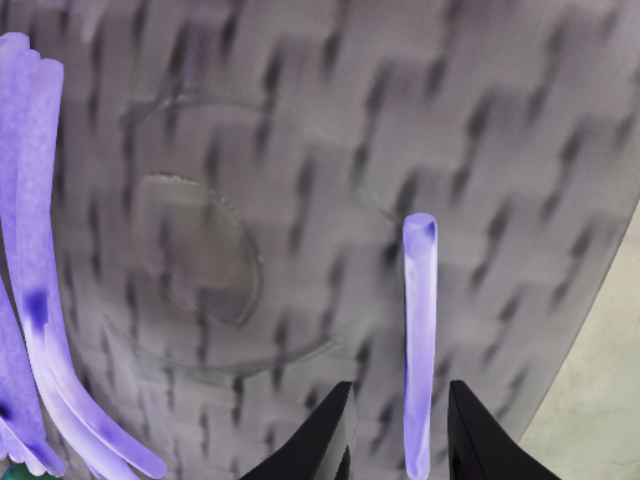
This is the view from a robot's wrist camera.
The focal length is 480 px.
Query: Looking at the image, is the point at (57, 69) situated on the gripper's left or right? Use a full sentence.
Result: Relative to the end effector, the point at (57, 69) falls on the left.
Query: For alignment with the point at (55, 143), how should the TCP move sideways and vertically in the tool frame (mm)? Use a full sentence.
Result: To line the gripper up with the point at (55, 143), it should move 79 mm left and 61 mm up.
Query: How much should the hand move up or down, in its own frame, to line up with the point at (27, 41) (mm)? Use a full sentence.
Result: In the end effector frame, the vertical misalignment between the approach axis and the point at (27, 41) is 86 mm up.
Query: Camera-to-point at (55, 143) range (mm)? Use a full sentence.
Result: The point at (55, 143) is at a depth of 90 mm.
Query: The gripper must shift which way to line up with the point at (27, 41), left or right? Use a full sentence.
Result: Compared with the jaws, the point at (27, 41) is off to the left.
Query: How far should the end effector advance along its axis to be level with the point at (27, 41) (mm)? Use a full sentence.
Result: The forward offset of the point at (27, 41) from the gripper's fingertips along the tool axis is 5 mm.
Query: What is the depth value of the point at (57, 69) (mm)? Use a full sentence.
Result: The distance from the camera to the point at (57, 69) is 81 mm.
